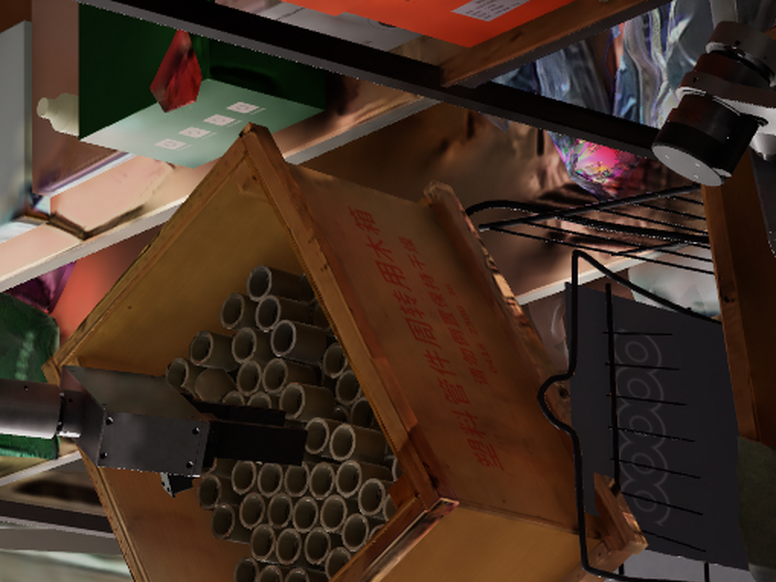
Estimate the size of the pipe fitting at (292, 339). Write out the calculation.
Real span ~ 4.8 cm
Edge pixels: (271, 334), (325, 348)
Span in pixels = sqrt((325 - 271)**2 + (348 - 334)**2) = 56 px
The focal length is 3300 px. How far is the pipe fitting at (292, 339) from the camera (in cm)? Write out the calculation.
Distance from the camera = focal length * real span / span in pixels = 3300 * 4.8 / 56 = 282.9 cm
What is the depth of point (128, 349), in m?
2.908
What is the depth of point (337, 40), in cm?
267.1
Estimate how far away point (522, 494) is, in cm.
266.5
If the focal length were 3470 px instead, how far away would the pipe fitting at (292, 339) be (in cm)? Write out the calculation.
Distance from the camera = focal length * real span / span in pixels = 3470 * 4.8 / 56 = 297.4 cm
